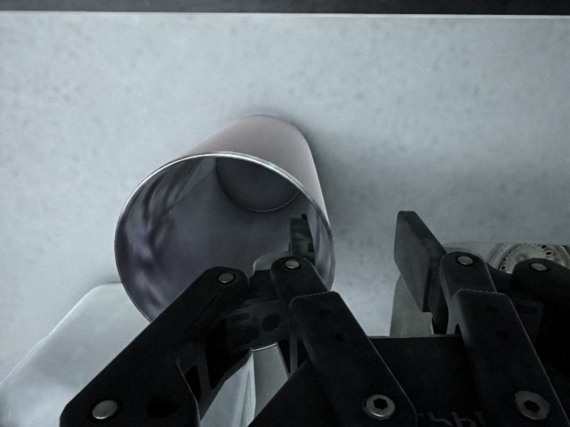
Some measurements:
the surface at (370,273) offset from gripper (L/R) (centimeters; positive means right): 4.2
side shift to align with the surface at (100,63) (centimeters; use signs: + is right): -14.3
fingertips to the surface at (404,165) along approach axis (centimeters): 13.3
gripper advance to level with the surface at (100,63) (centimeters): 15.2
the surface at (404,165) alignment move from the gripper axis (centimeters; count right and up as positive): 5.9, -1.2
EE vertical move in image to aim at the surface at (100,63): up
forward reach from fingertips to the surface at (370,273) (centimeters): 13.3
